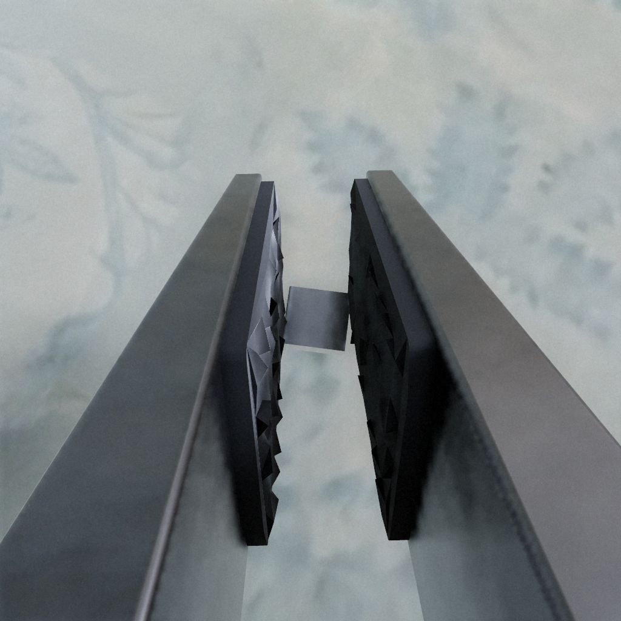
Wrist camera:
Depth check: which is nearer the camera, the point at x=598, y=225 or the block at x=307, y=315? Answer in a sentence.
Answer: Of the point at x=598, y=225 and the block at x=307, y=315, nearest the camera position is the block at x=307, y=315.
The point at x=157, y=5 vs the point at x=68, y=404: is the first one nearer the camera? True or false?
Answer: False.
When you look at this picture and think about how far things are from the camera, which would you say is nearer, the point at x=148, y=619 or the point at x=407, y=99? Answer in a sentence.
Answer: Checking the point at x=148, y=619 against the point at x=407, y=99, the one with less depth is the point at x=148, y=619.
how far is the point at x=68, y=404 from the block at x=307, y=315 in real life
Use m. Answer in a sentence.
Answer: The distance of the block at x=307, y=315 from the point at x=68, y=404 is about 0.069 metres.
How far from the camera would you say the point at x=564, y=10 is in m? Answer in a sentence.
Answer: Along the camera's viewing axis, the point at x=564, y=10 is 0.139 metres out.
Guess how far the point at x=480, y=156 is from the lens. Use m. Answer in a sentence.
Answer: The camera sees the point at x=480, y=156 at a depth of 0.128 metres.
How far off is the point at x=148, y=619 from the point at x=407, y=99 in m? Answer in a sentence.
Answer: The segment joining the point at x=407, y=99 and the point at x=148, y=619 has a length of 0.137 metres.
